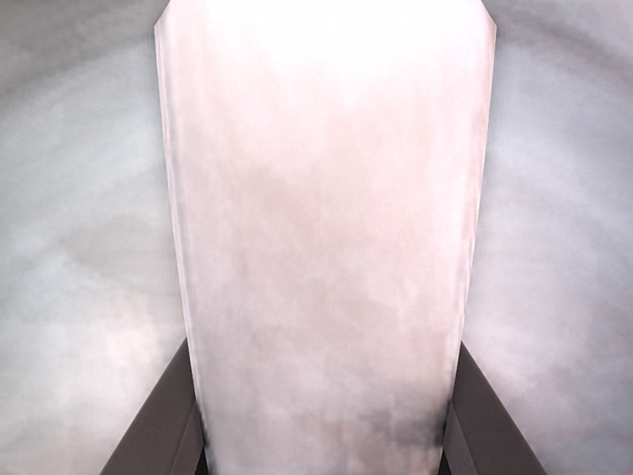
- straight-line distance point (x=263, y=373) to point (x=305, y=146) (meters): 0.028
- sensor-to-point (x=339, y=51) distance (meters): 0.065
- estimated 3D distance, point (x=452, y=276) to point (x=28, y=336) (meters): 0.067
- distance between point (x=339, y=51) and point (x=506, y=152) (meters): 0.035
